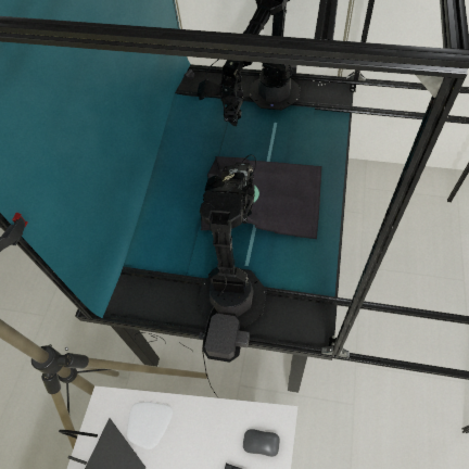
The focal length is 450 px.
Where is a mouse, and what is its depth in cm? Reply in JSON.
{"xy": [261, 443], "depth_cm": 118.7}
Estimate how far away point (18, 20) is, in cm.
50.4
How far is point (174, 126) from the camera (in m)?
1.817
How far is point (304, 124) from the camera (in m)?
1.798
